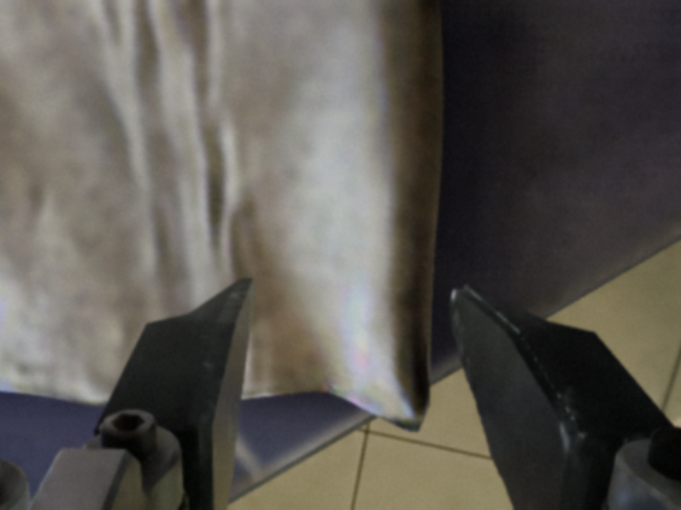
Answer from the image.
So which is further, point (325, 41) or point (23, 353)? point (23, 353)
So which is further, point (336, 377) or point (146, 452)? point (336, 377)
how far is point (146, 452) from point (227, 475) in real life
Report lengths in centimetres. 2.9
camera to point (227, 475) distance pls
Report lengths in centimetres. 9.2
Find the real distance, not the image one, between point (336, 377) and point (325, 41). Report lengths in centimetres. 6.9
